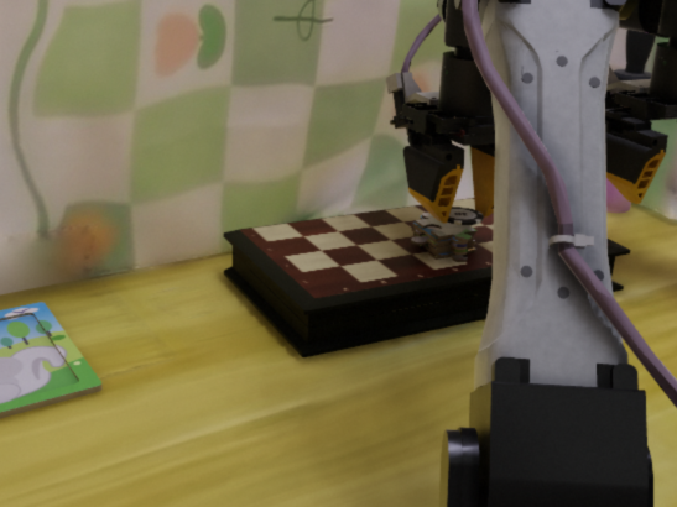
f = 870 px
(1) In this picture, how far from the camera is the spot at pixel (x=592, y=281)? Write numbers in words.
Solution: Three hundred seventy-two millimetres
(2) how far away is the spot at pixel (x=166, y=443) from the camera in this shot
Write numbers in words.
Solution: Five hundred ninety-one millimetres
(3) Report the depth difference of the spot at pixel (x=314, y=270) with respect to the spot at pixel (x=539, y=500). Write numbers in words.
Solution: Three hundred eighty-eight millimetres
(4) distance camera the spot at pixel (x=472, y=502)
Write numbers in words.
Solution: Three hundred seventy millimetres
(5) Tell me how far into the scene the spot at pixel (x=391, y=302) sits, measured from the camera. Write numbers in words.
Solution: Seven hundred twenty-six millimetres
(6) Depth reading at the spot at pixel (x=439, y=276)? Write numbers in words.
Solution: Seven hundred forty-six millimetres
